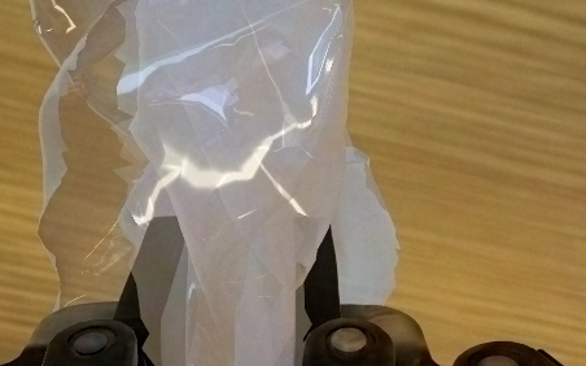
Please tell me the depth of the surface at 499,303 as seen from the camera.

22.1cm

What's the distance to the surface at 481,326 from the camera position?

22.4cm

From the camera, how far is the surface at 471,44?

19.4cm

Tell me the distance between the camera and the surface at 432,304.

22.1cm

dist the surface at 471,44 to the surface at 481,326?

7.3cm

